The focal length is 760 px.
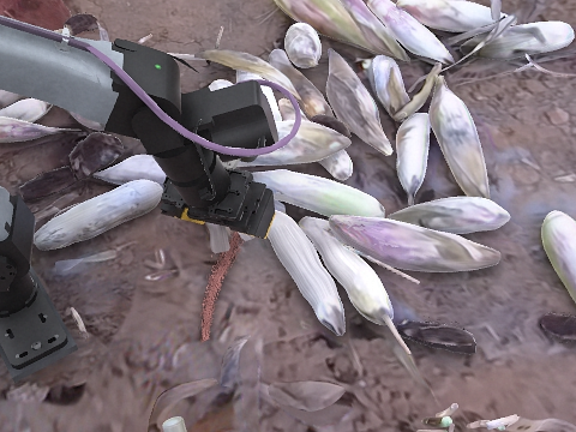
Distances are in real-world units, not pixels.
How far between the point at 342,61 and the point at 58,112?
475mm

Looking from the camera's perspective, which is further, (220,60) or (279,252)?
(220,60)

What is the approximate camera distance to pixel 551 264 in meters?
1.112

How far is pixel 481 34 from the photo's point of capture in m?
1.332

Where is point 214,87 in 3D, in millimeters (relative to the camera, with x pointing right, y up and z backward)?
(-119, 208, -1224)

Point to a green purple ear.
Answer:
(24, 131)

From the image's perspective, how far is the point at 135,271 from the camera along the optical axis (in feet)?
3.464

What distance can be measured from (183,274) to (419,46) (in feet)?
1.961

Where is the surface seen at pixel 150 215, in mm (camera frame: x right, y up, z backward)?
(-200, 1, -1107)

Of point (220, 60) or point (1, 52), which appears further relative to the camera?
point (220, 60)

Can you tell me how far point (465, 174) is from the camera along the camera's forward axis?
1145 millimetres

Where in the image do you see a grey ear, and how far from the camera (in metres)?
(466, 156), 1.150 metres

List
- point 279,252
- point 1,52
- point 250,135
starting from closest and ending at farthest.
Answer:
point 1,52 < point 250,135 < point 279,252

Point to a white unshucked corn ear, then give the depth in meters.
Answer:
(119, 210), 1.077 meters

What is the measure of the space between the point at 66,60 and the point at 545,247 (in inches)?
29.43

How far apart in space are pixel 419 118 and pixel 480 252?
25.8 cm

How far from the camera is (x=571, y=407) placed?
0.977m

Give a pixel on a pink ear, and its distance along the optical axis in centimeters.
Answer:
(420, 241), 103.1 centimeters

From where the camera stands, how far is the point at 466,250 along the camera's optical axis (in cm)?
105.1

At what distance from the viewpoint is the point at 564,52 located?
136.4 centimetres

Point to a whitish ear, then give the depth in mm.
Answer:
(564,239), 1080 mm

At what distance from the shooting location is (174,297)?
103.5cm
